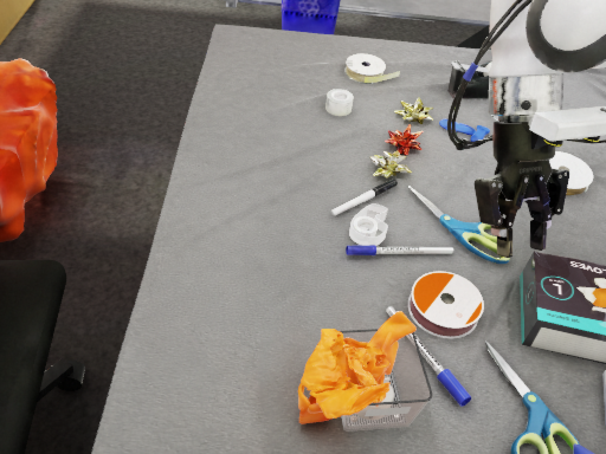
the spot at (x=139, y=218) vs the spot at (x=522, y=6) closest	the spot at (x=522, y=6)
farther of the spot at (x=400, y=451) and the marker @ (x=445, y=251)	the marker @ (x=445, y=251)
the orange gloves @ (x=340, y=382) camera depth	71 centimetres
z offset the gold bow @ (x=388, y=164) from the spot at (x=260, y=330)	26 centimetres
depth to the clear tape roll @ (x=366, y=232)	98 centimetres
